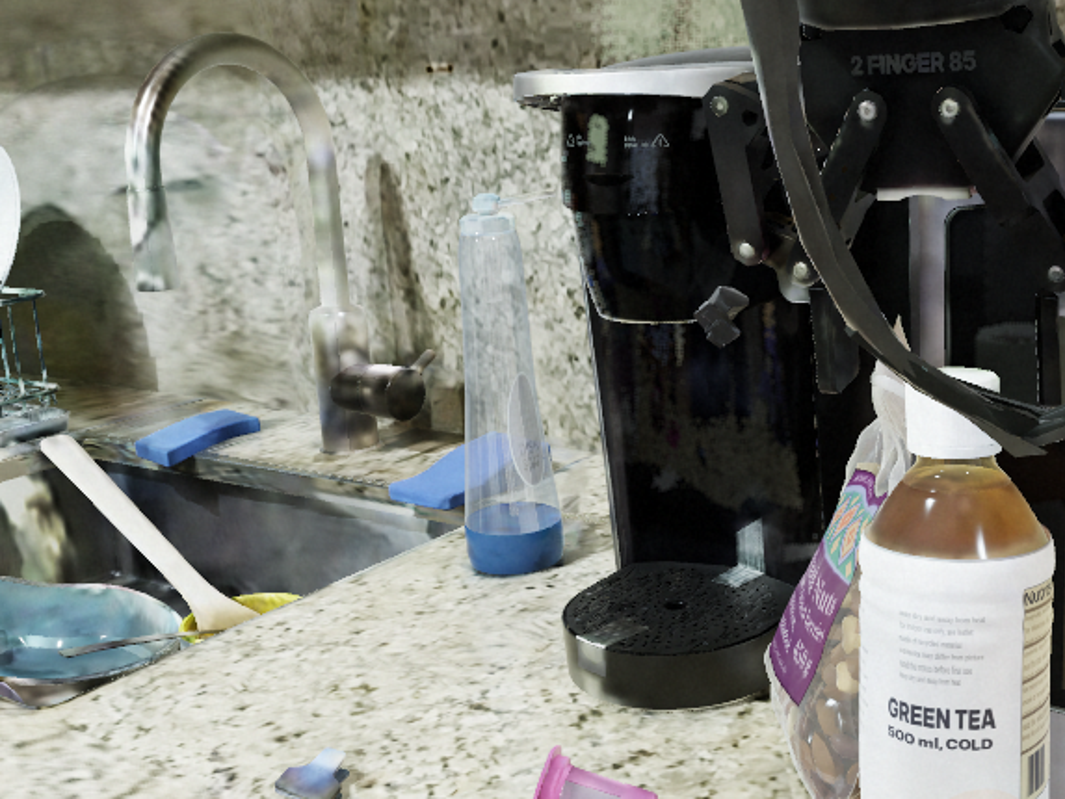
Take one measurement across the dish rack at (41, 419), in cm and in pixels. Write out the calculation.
Real size ≈ 13.9 cm
Edges: (35, 289), (35, 440)
Size in the image = 440 − 289 = 151 px
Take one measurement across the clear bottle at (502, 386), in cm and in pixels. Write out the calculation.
Real size ≈ 21.2 cm
Edges: (491, 234), (517, 573)
Size in the image = √((517 − 491)² + (573 − 234)²) = 340 px
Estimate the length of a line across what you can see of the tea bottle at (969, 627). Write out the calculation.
Real size ≈ 6.2 cm
Edges: (861, 627), (1051, 627)
Size in the image = 1051 − 861 = 190 px
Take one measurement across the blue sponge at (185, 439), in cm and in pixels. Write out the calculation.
Real size ≈ 10.6 cm
Edges: (141, 456), (248, 415)
Size in the image = √((248 − 141)² + (456 − 415)²) = 115 px
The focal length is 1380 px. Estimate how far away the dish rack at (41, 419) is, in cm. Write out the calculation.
Distance = focal length × real size / size in the image = 1380 × 13.9 / 151 = 127.0 cm
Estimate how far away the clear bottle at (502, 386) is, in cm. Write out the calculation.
Distance = focal length × real size / size in the image = 1380 × 21.2 / 340 = 86.0 cm
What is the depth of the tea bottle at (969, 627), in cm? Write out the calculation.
Distance = focal length × real size / size in the image = 1380 × 6.2 / 190 = 45.0 cm
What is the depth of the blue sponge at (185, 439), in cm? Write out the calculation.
Distance = focal length × real size / size in the image = 1380 × 10.6 / 115 = 127.2 cm
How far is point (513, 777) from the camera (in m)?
0.625
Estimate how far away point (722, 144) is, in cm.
43.5
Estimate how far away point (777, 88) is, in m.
0.254
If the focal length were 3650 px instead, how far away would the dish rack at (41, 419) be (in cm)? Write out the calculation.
Distance = focal length × real size / size in the image = 3650 × 13.9 / 151 = 336.0 cm
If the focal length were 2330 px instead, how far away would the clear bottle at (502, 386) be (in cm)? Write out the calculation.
Distance = focal length × real size / size in the image = 2330 × 21.2 / 340 = 145.3 cm
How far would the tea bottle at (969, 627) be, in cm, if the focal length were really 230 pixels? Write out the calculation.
Distance = focal length × real size / size in the image = 230 × 6.2 / 190 = 7.5 cm
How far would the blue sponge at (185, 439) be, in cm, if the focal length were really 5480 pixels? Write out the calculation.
Distance = focal length × real size / size in the image = 5480 × 10.6 / 115 = 505.1 cm
